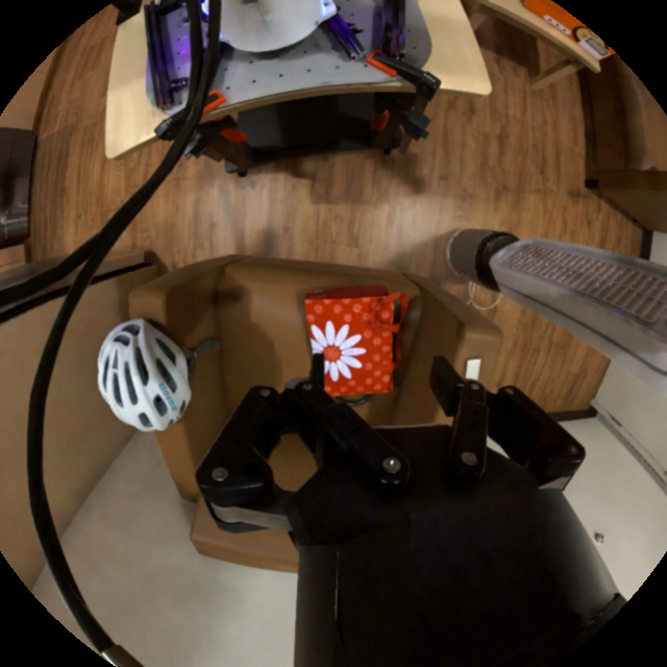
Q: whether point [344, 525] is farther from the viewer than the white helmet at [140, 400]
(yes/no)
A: no
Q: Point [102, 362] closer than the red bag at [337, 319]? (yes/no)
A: yes
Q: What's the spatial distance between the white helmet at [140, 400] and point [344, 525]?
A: 48.4 cm
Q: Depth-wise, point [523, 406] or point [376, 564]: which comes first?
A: point [376, 564]
